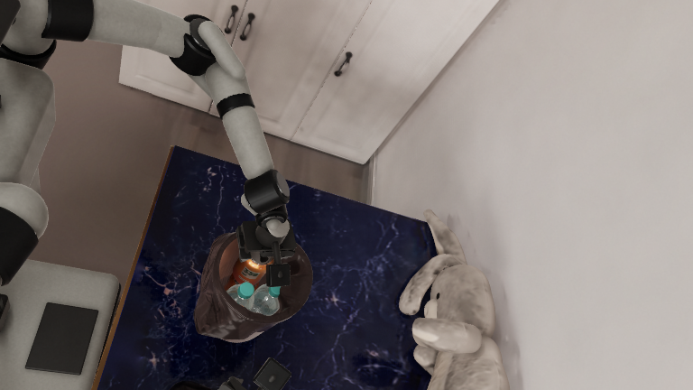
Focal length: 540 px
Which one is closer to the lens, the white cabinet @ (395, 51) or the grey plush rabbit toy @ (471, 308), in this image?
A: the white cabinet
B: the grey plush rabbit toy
B
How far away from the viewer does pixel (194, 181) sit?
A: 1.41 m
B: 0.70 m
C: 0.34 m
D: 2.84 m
A
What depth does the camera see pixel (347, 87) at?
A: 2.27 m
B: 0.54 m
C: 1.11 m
A
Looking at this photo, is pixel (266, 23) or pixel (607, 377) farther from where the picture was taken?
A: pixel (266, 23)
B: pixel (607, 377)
A
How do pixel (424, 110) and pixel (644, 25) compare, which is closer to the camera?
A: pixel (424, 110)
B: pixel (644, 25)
B
